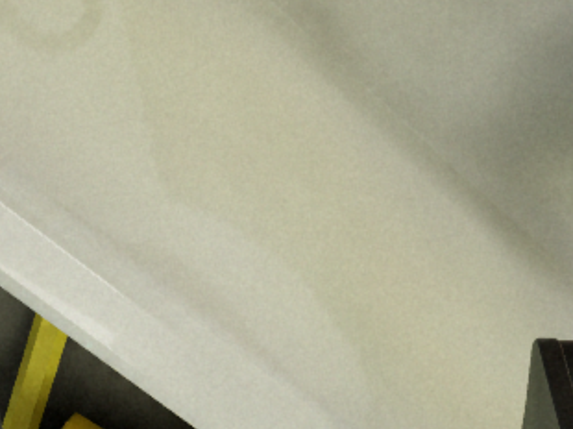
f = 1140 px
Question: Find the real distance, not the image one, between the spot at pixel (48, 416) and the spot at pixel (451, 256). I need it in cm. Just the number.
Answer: 11.5

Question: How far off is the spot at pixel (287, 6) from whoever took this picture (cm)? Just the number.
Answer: 21.8

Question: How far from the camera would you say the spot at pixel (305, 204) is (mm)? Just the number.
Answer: 177

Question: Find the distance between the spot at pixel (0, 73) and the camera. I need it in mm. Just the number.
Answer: 143

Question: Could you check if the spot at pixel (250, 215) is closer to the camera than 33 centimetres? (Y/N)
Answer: Y

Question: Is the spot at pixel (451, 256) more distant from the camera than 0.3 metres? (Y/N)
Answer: N

